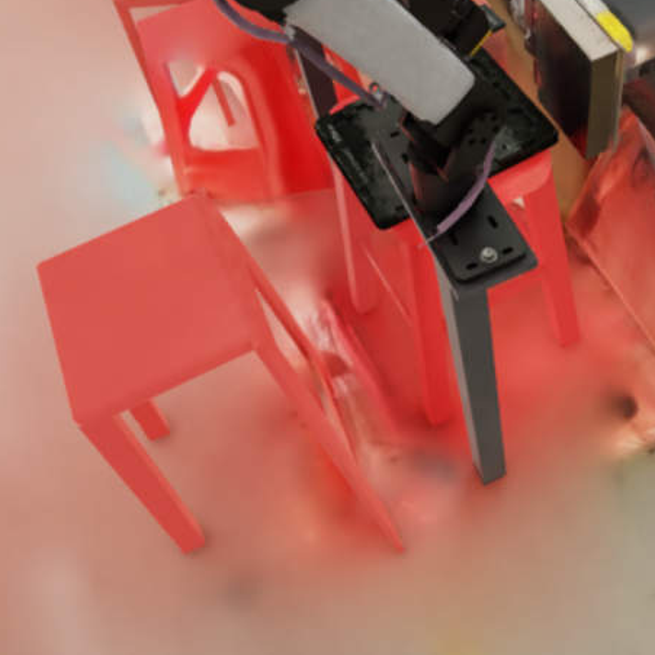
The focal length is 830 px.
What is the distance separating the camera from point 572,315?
1446 mm

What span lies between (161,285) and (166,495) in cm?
35.1

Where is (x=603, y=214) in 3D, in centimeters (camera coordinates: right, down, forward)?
(48.7, -19.9, 142.9)

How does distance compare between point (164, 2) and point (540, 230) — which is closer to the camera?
point (540, 230)

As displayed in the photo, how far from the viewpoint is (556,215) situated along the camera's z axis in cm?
121.8

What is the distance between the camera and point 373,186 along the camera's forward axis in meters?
1.10

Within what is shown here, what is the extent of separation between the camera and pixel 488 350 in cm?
102.7

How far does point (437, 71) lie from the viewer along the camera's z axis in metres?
0.62

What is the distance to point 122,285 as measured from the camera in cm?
113.3

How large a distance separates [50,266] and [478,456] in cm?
69.6

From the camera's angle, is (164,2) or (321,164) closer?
(164,2)

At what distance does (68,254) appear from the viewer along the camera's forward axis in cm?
118.0

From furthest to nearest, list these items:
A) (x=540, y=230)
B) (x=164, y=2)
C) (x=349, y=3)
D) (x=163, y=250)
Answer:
(x=164, y=2) > (x=540, y=230) > (x=163, y=250) > (x=349, y=3)

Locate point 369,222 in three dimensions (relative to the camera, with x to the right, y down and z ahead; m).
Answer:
(0.074, -0.183, 1.444)

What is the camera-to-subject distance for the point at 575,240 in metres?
1.62

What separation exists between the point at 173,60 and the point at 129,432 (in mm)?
714

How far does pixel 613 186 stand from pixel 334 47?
94.6 centimetres

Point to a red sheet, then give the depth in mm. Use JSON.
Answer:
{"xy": [609, 224], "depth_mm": 1421}
